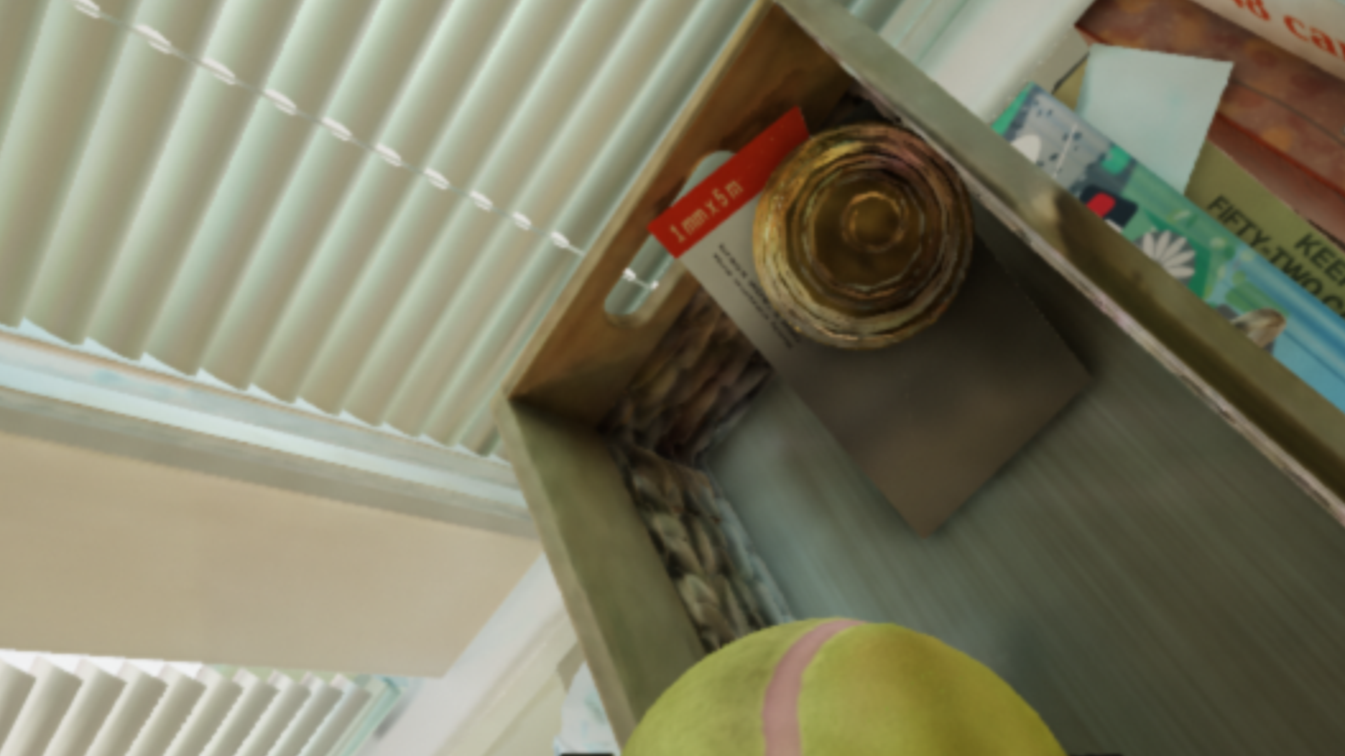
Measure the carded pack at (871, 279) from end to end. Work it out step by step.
True size: about 14.0 cm
Edges: (750, 142), (1020, 447)
Size in pixels = sqrt((1020 - 750)^2 + (447 - 142)^2) = 407 px
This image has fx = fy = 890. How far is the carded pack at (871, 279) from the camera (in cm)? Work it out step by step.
Distance = focal length * true size / size in pixels = 890 * 14.0 / 407 = 30.6 cm
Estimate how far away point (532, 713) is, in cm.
64.1
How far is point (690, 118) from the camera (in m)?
0.303
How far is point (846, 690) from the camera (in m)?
0.096
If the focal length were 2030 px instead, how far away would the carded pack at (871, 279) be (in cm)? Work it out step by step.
Distance = focal length * true size / size in pixels = 2030 * 14.0 / 407 = 69.8 cm
